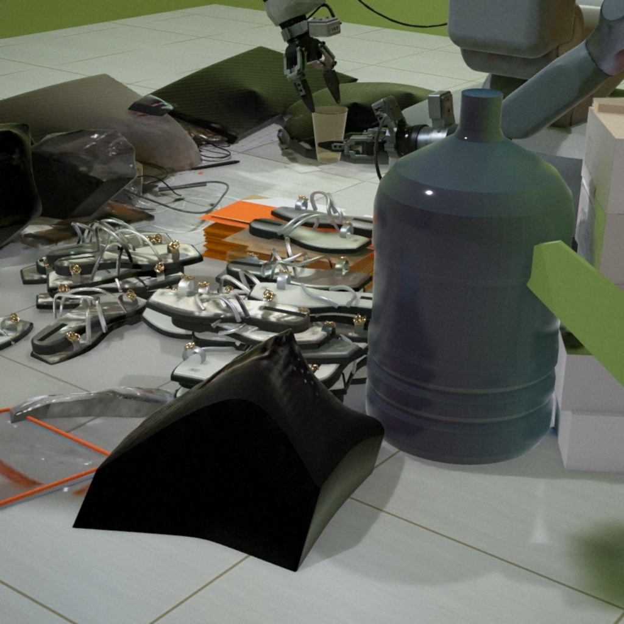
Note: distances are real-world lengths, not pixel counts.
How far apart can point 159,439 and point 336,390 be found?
323 mm

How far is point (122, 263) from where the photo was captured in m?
2.130

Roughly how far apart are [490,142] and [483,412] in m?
0.356

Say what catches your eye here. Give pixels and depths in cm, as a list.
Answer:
- translucent drinking cup (324, 125): 208.2 cm
- blue water jug (469, 359): 154.7 cm
- sandal (288, 315): 177.6 cm
- black bag (261, 467): 146.2 cm

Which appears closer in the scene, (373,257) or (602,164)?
(602,164)

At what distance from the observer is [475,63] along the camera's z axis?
7.379 feet

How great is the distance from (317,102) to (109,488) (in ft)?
6.310

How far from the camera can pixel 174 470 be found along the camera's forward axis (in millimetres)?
1483

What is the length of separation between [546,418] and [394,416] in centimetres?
21.4

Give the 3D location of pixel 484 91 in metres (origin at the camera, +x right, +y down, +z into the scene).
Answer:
(0.227, -0.290, 1.551)

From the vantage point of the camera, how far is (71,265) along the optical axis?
2.096 meters

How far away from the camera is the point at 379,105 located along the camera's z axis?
202.1 cm

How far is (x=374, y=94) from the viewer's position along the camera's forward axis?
10.088ft

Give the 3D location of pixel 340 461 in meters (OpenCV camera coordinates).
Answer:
(0.036, 0.188, 1.482)

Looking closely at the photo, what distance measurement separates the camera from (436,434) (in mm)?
1595

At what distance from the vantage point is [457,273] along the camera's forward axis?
1.499 m

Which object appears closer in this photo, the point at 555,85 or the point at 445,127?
the point at 555,85

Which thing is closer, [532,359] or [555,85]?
[532,359]
